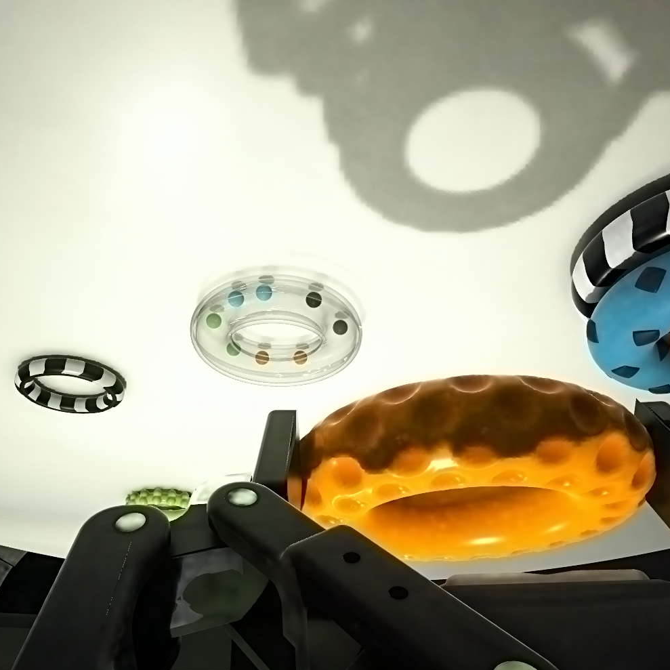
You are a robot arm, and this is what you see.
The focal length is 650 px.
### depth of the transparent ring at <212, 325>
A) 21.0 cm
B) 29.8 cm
B)

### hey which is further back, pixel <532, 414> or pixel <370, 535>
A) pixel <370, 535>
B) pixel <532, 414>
A)

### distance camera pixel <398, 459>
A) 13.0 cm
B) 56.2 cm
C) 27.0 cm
A)

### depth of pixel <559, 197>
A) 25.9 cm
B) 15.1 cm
A)

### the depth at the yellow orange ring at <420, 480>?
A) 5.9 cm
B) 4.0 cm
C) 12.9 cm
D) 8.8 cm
C)

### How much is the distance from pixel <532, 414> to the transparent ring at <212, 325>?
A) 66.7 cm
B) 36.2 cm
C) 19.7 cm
C)

